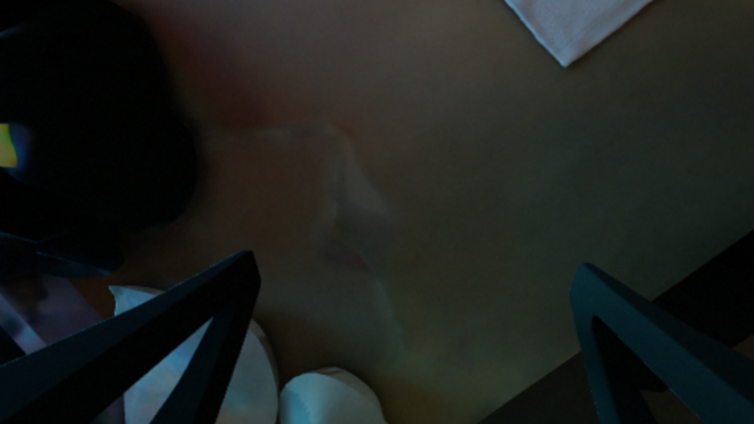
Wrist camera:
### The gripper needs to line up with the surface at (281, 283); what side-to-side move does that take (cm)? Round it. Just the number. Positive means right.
-17

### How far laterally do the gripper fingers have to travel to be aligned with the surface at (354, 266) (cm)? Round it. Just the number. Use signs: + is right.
-8

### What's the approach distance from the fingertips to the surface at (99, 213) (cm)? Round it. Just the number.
20

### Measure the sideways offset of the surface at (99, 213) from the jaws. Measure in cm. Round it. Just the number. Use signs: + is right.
-31

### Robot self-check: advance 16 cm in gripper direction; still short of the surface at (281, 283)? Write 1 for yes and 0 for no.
1

